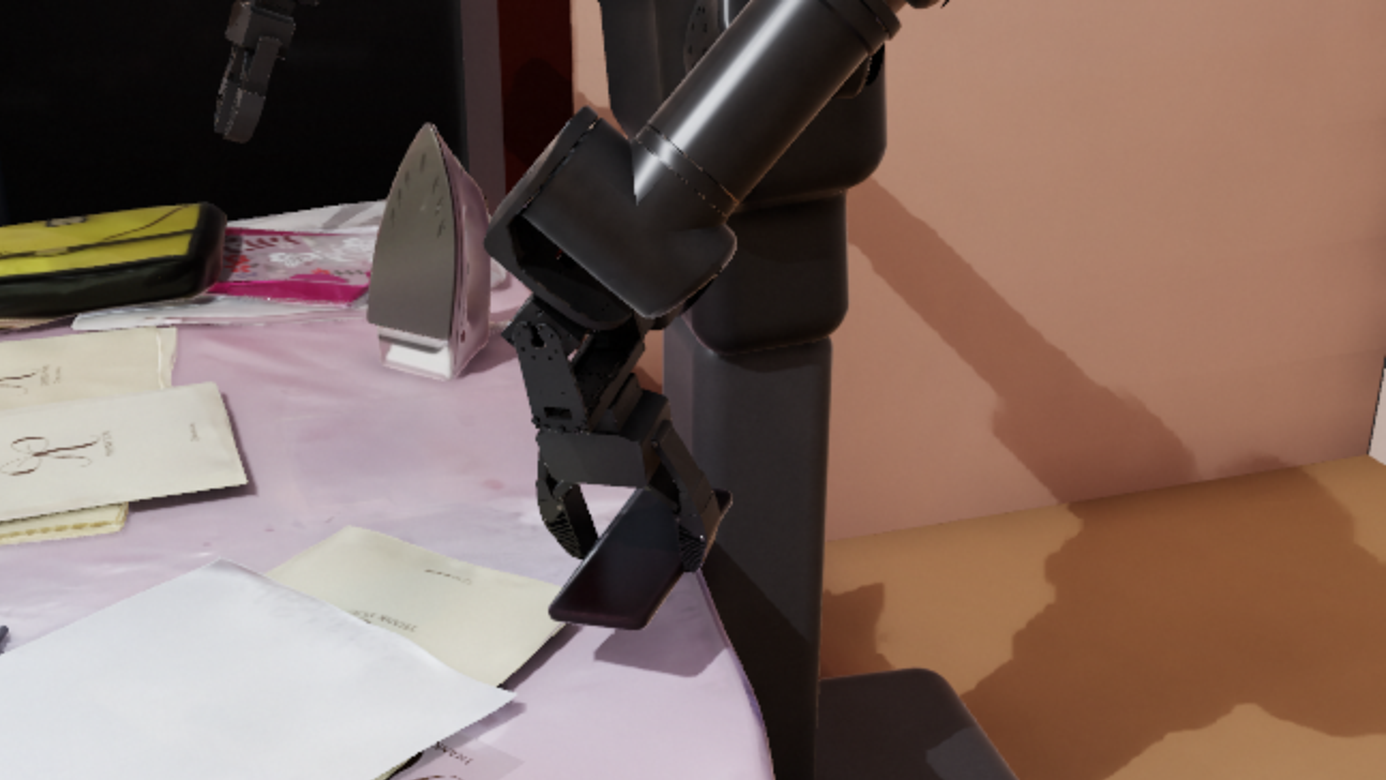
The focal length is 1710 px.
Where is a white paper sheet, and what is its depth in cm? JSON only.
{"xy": [116, 716], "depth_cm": 118.3}
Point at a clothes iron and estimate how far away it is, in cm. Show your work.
Pixel: (438, 326)
Edge pixels: (407, 150), (449, 381)
Apparent span = √((449 - 407)² + (381 - 150)²) = 235 px
True span ≈ 23.8 cm
Distance from the camera = focal length · true span / apparent span = 1710 · 23.8 / 235 = 173.2 cm
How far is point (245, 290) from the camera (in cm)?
198.3
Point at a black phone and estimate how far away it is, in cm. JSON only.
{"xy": [611, 571], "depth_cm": 123.8}
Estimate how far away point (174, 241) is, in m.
1.97
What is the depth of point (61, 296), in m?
1.93
